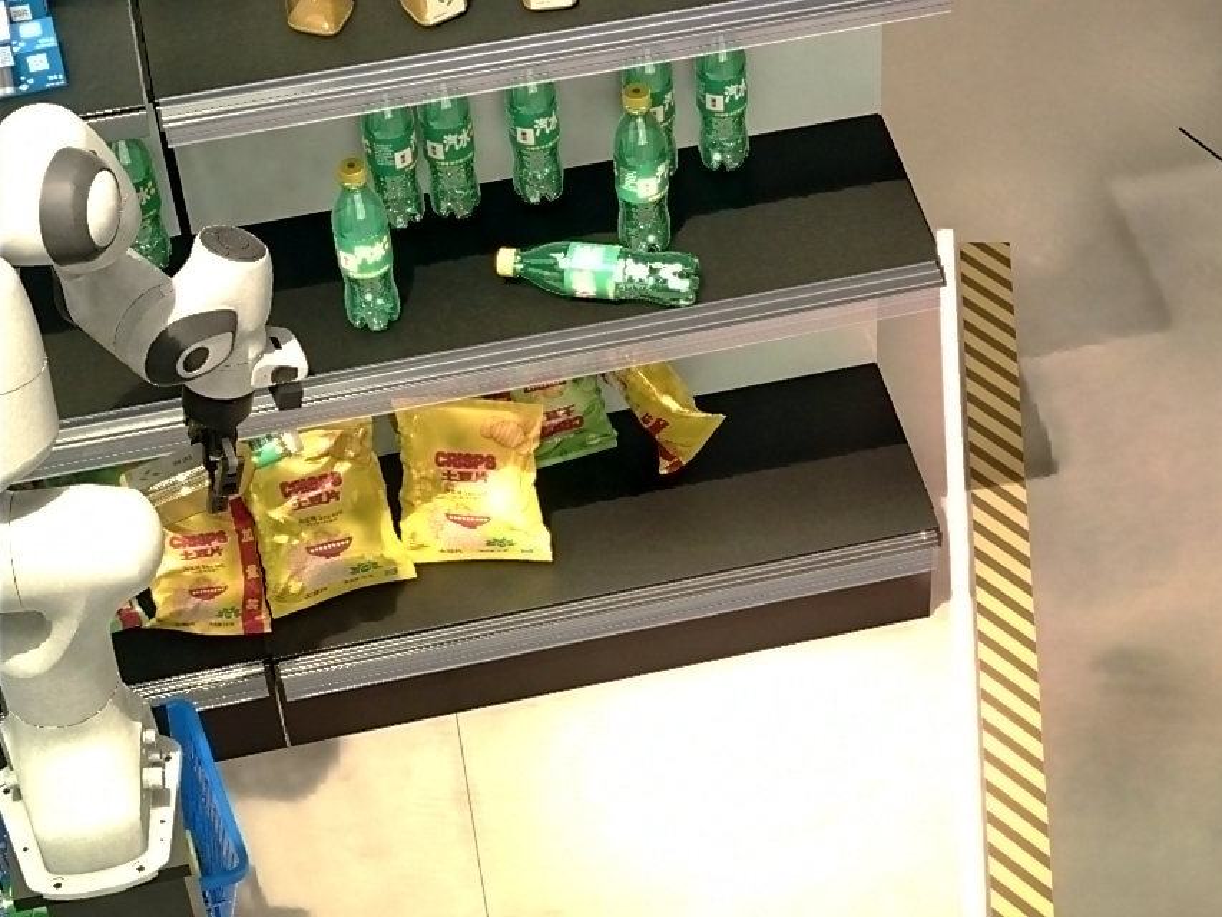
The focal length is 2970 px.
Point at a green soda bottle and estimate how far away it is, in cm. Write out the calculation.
Location: (353, 208)
Edges: (338, 259), (392, 250)
Size in pixels = √((392 − 338)² + (259 − 250)²) = 55 px
Actual size ≈ 6.1 cm
Distance from the camera = focal length × actual size / size in pixels = 2970 × 6.1 / 55 = 329.4 cm
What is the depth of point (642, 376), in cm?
372.2
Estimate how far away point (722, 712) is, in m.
3.82
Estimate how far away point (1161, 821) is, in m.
3.69
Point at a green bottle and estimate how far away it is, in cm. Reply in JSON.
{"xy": [536, 103], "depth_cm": 342.1}
